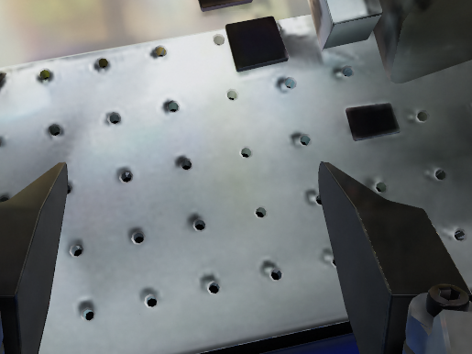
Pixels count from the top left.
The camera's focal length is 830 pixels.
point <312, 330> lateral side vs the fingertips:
Right.
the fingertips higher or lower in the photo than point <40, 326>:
Higher.
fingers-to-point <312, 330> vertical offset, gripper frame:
Down: 5 inches.
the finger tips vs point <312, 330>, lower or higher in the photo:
Higher.
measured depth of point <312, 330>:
13 inches.
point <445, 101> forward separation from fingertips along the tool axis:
6 inches.
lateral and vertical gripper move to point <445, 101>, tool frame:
Right: 4 inches, then down: 2 inches.
